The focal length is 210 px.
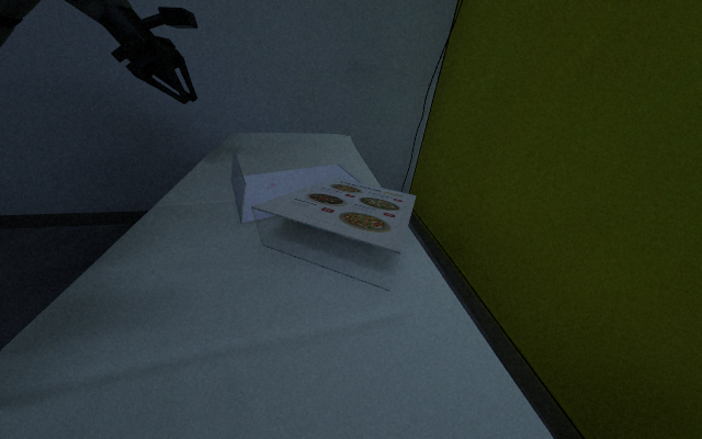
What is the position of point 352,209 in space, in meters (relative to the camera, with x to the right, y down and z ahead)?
(0.003, -0.017, 0.347)

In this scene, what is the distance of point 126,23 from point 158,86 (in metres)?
0.090

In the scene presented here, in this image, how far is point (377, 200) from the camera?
1.367 feet

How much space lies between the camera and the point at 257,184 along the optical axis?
0.506 metres

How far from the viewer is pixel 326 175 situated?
582mm

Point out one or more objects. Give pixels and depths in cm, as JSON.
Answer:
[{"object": "white thai food menu stand", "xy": [370, 231], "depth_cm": 27.9}]

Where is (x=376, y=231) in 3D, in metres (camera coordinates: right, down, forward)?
(0.034, 0.015, 0.282)

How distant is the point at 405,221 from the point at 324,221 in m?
0.131

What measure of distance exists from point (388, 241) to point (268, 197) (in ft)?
1.039

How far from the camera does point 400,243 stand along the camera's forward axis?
10.24 inches

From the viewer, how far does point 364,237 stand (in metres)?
0.259

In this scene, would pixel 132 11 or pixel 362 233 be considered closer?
pixel 362 233

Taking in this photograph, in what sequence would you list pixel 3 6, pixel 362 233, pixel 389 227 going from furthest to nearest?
pixel 3 6 > pixel 389 227 > pixel 362 233

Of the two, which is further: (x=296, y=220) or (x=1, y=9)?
(x=1, y=9)

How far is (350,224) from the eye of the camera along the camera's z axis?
0.948 feet

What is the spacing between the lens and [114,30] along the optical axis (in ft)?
1.167

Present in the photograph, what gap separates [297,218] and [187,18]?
0.419m

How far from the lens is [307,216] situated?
29.1 centimetres
